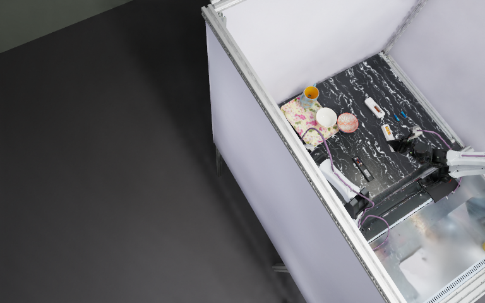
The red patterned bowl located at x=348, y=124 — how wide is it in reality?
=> 0.11 metres.
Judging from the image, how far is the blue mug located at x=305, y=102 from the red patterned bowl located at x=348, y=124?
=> 0.28 metres.
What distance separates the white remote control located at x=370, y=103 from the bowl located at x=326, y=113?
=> 0.27 metres.
